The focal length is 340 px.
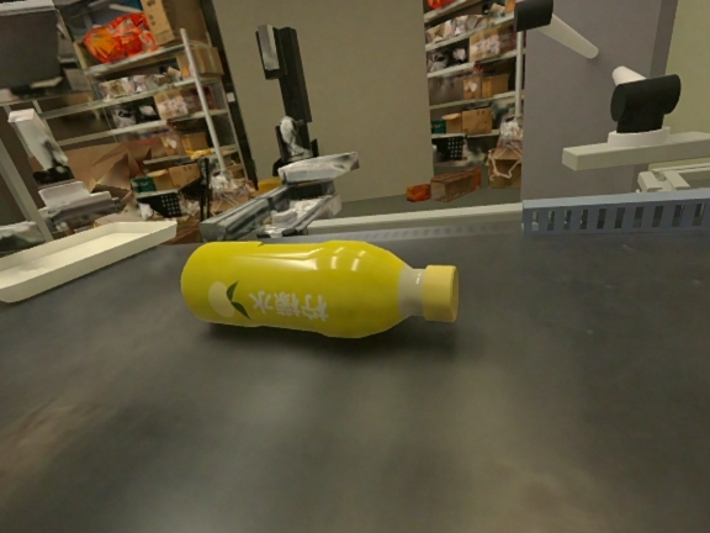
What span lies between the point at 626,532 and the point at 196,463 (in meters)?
0.155

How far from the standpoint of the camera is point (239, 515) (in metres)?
0.122

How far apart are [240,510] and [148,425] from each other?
0.258 ft

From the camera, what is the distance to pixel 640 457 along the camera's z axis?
124mm

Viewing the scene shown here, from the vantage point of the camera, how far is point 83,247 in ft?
1.843

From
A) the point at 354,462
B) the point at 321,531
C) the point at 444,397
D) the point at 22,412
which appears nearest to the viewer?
the point at 321,531

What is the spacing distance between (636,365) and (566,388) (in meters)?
0.036

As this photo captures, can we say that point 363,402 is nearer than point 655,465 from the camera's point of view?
No

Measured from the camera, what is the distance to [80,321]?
0.973 feet

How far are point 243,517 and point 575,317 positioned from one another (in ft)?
0.635

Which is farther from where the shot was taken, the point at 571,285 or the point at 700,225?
the point at 700,225

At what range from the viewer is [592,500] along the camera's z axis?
0.113 m

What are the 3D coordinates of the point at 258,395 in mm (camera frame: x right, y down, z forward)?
(-52, 69, 178)

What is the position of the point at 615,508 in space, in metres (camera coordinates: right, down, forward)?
(0.081, 0.076, 0.110)

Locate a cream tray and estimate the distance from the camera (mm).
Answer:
(9, 274), 474 mm

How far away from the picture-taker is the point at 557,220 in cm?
30.7

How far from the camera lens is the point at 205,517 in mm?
123

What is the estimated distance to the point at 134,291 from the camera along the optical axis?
0.343 meters
